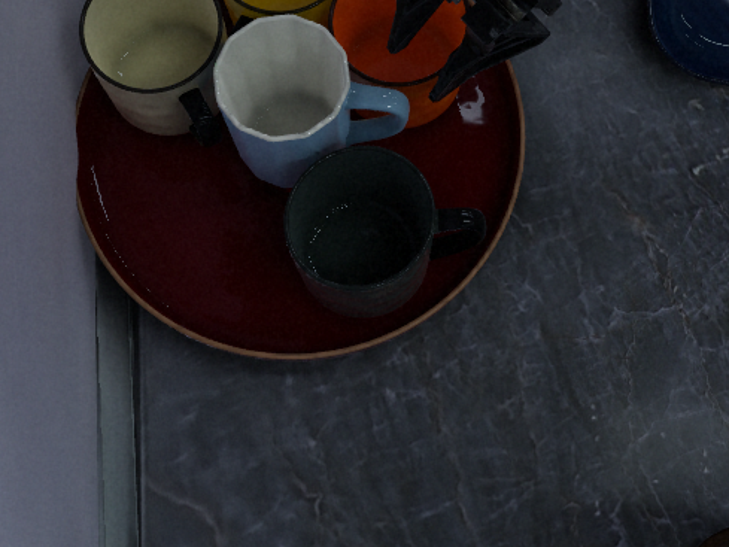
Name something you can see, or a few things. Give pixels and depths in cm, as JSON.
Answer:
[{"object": "dark green mug", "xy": [334, 222], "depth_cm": 93.4}, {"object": "cream mug", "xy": [131, 18], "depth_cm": 95.5}, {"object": "light blue mug", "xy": [306, 93], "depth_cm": 95.5}]

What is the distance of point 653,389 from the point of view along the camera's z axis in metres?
0.913

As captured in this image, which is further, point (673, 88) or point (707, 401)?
point (673, 88)

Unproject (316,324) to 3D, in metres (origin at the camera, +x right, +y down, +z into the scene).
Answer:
(-0.031, 0.033, 0.924)

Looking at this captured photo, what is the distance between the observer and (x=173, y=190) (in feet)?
3.121

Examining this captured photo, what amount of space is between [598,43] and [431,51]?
0.118 m

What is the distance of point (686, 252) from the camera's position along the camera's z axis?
0.938 m

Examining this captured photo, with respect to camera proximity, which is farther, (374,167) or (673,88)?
(673,88)

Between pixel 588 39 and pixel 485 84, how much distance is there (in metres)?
0.081

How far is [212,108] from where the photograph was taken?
94.5cm

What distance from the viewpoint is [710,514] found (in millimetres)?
890

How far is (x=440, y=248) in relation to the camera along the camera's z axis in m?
0.914

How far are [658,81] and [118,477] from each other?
0.451 meters

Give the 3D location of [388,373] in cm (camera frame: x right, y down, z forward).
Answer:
(1.6, 6.5, 92.1)

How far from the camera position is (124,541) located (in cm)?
90.9

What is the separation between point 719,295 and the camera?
0.929 metres

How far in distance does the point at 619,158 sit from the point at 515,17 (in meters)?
0.237
